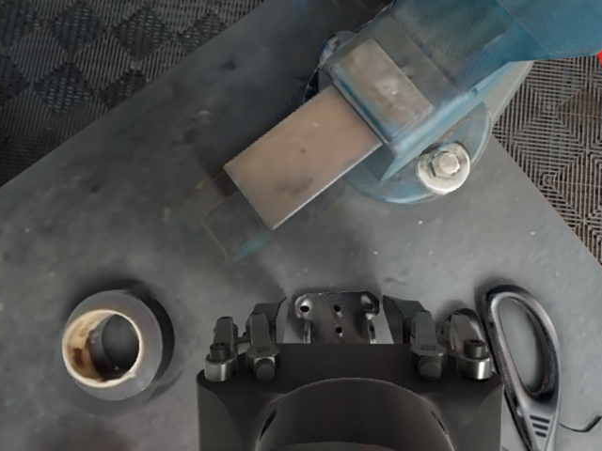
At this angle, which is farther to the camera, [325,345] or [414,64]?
[414,64]

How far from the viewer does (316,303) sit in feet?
0.768

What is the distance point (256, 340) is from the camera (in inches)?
5.29

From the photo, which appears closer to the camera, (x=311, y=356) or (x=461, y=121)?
(x=311, y=356)

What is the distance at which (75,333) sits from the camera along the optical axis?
0.228 m

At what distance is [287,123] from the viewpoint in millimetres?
190

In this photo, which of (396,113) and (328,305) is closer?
(396,113)

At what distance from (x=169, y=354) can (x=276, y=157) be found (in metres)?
0.135

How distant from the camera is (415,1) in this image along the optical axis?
0.562 ft

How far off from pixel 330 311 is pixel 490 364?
125 millimetres

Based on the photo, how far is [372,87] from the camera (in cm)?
18.2

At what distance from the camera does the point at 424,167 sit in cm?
23.3

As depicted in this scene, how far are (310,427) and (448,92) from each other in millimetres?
157

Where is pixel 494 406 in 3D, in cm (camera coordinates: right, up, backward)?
(5.5, -5.1, -11.2)

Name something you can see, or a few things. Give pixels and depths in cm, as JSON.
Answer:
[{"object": "grey tape roll", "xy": [140, 313], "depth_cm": 22.7}, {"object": "scissors", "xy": [532, 417], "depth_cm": 21.6}]

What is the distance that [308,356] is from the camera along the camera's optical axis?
13.5cm

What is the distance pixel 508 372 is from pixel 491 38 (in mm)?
173

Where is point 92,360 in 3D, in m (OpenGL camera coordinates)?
(-0.120, -0.078, -0.231)
